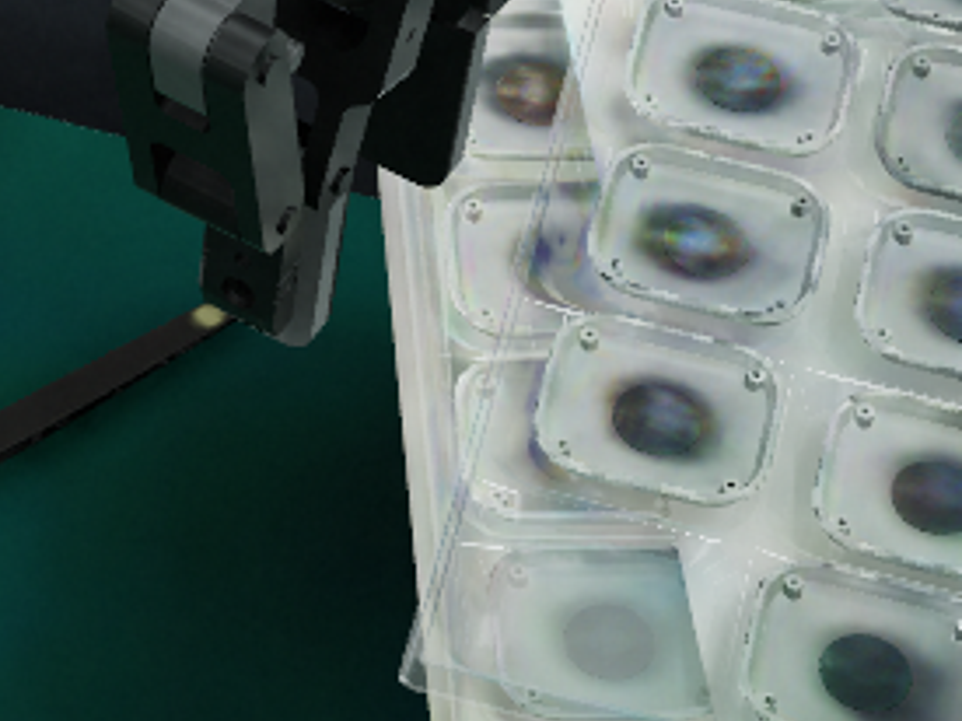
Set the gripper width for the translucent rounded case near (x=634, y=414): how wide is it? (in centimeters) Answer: I'd put it at 4.2 cm.
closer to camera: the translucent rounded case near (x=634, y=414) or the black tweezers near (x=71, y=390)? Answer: It looks like the translucent rounded case is nearer.
